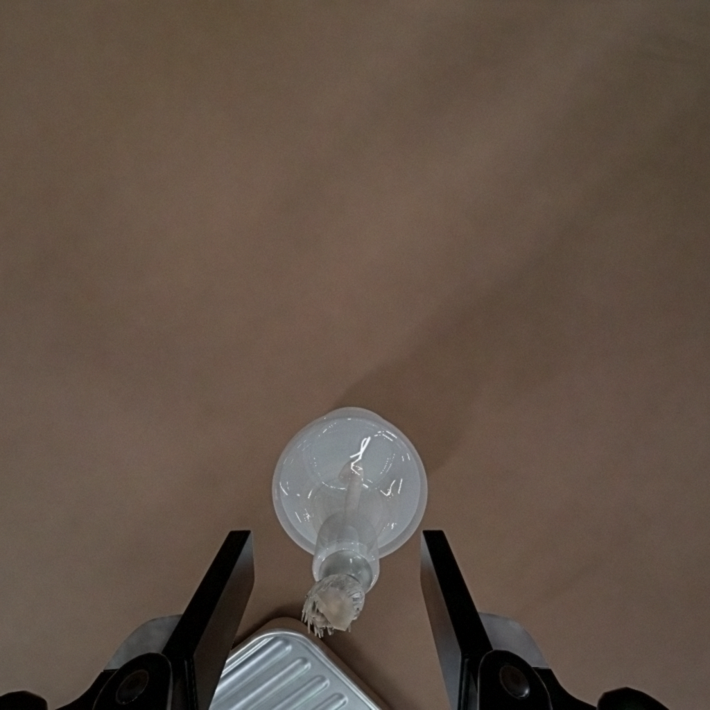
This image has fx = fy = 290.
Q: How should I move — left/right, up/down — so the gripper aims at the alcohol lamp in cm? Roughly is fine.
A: right: 0 cm, up: 1 cm
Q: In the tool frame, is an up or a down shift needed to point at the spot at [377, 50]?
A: up
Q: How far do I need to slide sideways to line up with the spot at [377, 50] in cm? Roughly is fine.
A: right: 2 cm
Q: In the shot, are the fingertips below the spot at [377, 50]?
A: yes
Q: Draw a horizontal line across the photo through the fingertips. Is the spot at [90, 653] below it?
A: yes
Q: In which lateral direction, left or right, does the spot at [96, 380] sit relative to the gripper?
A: left
